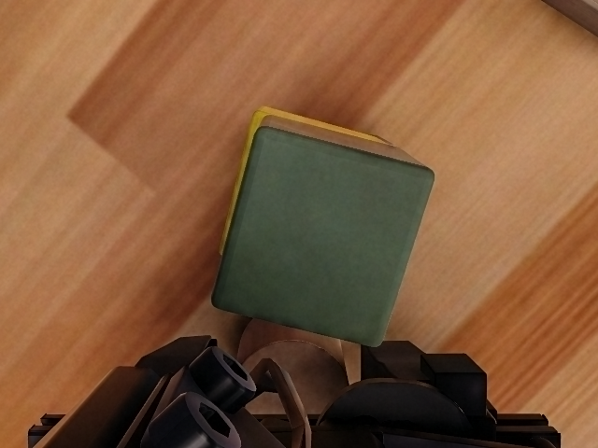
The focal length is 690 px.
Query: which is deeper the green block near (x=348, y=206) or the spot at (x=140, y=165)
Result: the spot at (x=140, y=165)
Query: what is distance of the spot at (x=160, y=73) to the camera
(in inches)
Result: 7.0 in
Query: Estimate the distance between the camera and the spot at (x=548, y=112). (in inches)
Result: 7.1 in
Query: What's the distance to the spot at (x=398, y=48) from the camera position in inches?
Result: 6.9 in
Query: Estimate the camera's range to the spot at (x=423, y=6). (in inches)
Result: 6.9 in
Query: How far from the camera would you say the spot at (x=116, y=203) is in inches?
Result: 7.2 in
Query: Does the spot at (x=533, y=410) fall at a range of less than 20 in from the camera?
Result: yes
